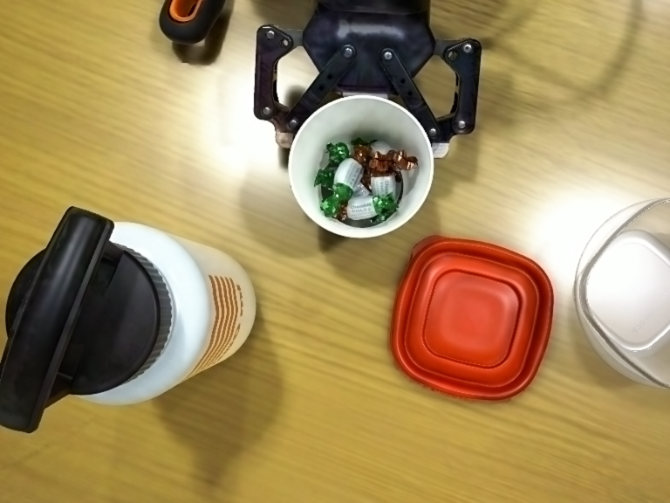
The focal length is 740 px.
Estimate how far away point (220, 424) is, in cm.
55.2
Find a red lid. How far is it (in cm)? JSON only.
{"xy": [466, 348], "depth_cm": 54.6}
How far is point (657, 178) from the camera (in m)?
0.557
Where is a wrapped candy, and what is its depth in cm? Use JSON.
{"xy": [348, 180], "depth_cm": 50.4}
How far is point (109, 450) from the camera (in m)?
0.553
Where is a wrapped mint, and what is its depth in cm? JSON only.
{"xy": [360, 204], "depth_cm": 49.9}
